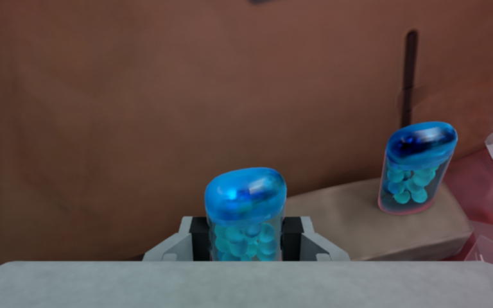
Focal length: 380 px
How much do the fingers need to go left or right to get in line with the filled capped tube located at [407, 196]?
9.8 centimetres right to line up with the filled capped tube located at [407, 196].
How far is it, along the gripper's heading, from the fingertips to the filled capped tube located at [407, 196]?
Still 3.4 centimetres.
